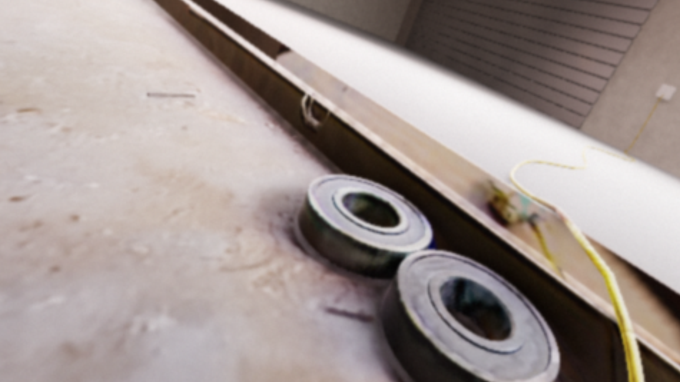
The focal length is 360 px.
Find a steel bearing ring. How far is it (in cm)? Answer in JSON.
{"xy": [321, 202], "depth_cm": 24.6}
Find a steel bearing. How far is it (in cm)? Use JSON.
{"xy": [526, 348], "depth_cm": 18.9}
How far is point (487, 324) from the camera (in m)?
0.222
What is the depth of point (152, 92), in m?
0.367
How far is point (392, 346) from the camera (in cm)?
18.5
